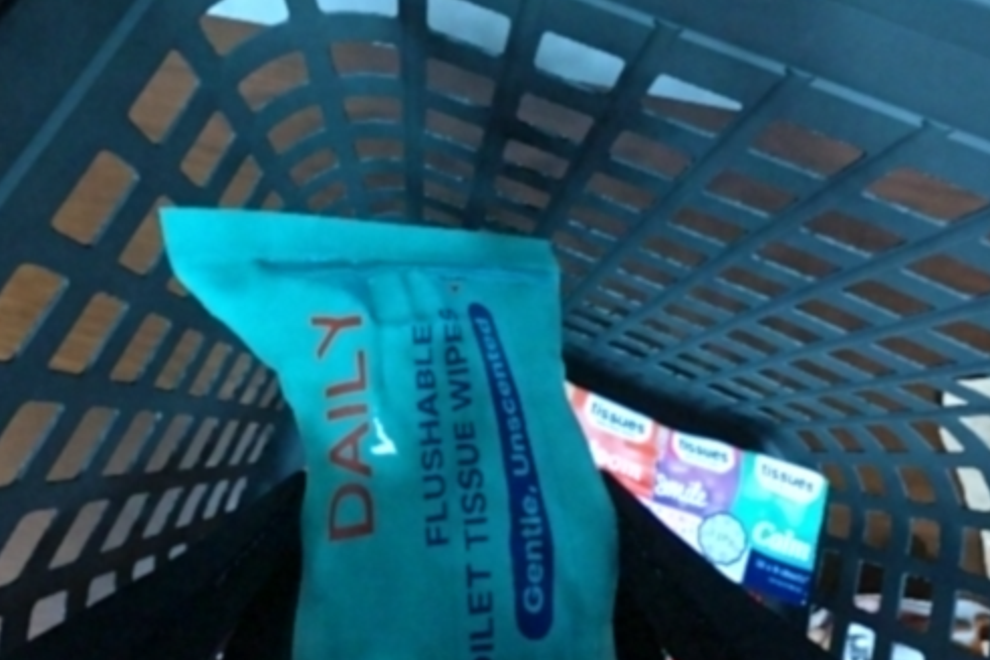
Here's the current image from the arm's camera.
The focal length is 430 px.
Next target the grey plastic basket seen at 21,49: what gripper-frame move gets the fingertips there? Left by 90 mm; up by 86 mm; forward by 36 mm
